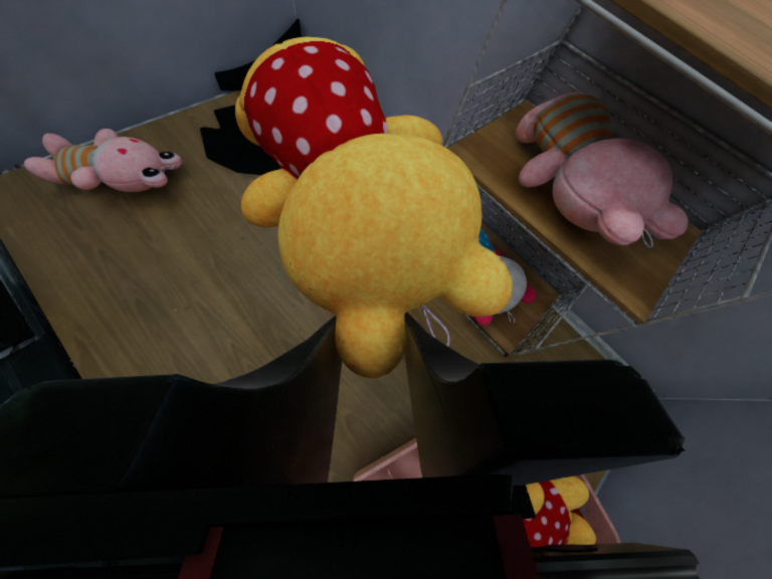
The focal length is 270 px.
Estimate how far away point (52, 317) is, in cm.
42.5
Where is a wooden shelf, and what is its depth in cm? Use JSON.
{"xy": [489, 154], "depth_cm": 34.1}
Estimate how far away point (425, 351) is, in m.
0.090
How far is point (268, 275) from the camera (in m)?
0.502
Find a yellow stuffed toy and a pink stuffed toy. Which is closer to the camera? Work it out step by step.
Yellow stuffed toy: at (359, 238), depth ≈ 10.9 cm
Pink stuffed toy: at (605, 199), depth ≈ 24.8 cm
Compare the depths: 10.9 < 24.8
Answer: yellow stuffed toy
